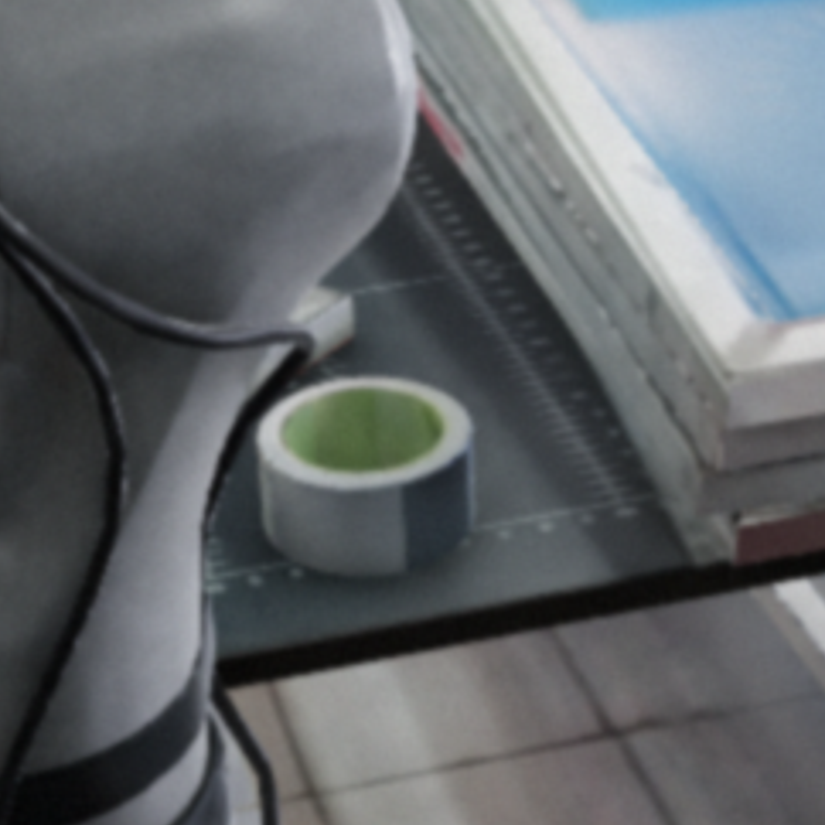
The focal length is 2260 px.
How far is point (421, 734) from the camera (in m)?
2.216
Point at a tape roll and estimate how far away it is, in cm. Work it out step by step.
Position in the image: (414, 455)
Endpoints: (259, 477), (473, 477)
Apparent size = 473 - 259 = 214 px
Real size: about 9.9 cm
Depth = focal length * real size / apparent size = 2260 * 9.9 / 214 = 104.6 cm
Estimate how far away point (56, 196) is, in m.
0.528
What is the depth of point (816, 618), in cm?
220.1
